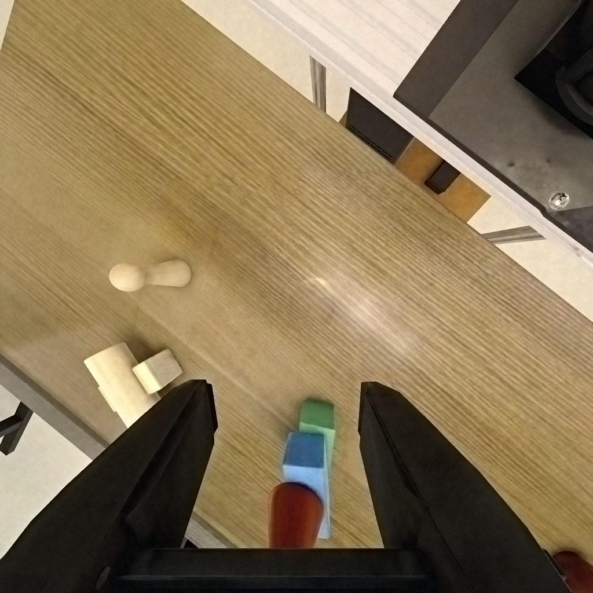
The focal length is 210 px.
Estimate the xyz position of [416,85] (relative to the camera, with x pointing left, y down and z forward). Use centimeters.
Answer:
(-8.4, -14.8, 14.4)

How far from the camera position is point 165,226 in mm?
186

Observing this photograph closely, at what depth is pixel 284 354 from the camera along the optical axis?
191mm

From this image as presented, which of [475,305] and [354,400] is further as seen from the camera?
[354,400]

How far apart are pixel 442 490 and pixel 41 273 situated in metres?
0.349

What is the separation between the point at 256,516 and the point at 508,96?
16.95 inches

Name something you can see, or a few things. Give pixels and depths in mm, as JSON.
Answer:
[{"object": "plain block", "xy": [160, 373], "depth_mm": 186}, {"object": "green block", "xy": [321, 414], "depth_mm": 177}, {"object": "red pawn", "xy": [302, 528], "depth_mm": 122}, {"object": "blue block", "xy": [309, 466], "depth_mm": 139}, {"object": "plain pawn", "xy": [127, 278], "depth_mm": 135}]

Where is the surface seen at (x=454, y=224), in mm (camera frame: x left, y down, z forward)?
(-118, -53, 153)

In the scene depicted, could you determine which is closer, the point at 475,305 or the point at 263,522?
the point at 475,305

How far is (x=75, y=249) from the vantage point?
204 millimetres

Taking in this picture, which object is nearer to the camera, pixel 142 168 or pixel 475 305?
pixel 475 305

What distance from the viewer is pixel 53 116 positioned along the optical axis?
18.4cm

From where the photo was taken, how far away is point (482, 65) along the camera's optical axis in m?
0.136

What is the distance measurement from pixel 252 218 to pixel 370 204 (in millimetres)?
96

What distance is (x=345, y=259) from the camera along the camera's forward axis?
16.9 centimetres

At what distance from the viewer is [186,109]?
0.167 meters

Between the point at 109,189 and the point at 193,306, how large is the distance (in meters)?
0.131

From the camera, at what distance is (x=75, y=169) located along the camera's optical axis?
0.623ft
